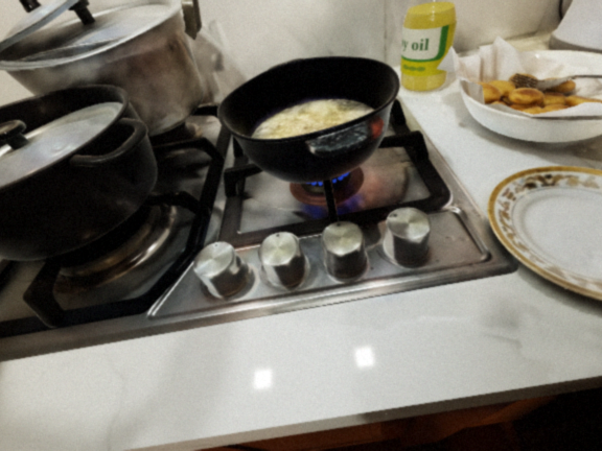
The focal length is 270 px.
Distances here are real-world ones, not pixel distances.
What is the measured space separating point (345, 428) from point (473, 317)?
0.462 meters

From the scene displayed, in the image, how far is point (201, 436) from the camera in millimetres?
196

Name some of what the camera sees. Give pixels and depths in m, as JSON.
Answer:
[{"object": "black frying pan", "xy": [352, 97], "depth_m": 0.335}, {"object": "burner knob", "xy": [231, 268], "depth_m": 0.247}, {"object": "steel gas hob", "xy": [475, 253], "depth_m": 0.234}]

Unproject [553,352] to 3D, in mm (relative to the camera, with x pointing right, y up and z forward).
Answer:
(177, -89, 173)

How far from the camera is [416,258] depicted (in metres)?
0.235

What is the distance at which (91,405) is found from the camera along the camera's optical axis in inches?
9.04

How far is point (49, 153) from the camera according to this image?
0.909 feet

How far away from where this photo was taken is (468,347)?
189 millimetres

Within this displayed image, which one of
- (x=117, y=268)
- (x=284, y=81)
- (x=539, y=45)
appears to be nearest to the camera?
(x=117, y=268)

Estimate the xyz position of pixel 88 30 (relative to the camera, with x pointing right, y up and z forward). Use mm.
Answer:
(-271, 253, 382)

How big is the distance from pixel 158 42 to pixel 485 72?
46.5cm

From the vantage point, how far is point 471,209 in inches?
10.35

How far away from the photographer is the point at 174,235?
1.128 feet

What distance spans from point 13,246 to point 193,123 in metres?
0.370

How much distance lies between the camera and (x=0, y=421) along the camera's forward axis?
0.240m

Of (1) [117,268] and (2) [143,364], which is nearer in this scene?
(2) [143,364]

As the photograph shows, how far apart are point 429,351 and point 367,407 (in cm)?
6.0

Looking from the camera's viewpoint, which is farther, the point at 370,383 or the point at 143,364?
the point at 143,364
